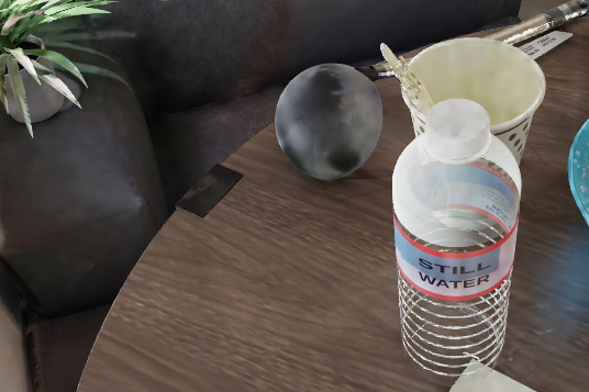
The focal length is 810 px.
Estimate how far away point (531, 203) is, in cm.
59.0
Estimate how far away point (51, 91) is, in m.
1.344
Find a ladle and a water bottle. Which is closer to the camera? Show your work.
Ladle: pixel (314, 112), depth ~ 57.6 cm
Water bottle: pixel (476, 237), depth ~ 38.3 cm
Compare the depths: 38.3 < 57.6
Closer to the camera: water bottle
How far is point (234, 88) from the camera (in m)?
1.692
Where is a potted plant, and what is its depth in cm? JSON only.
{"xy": [10, 59], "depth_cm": 128.1}
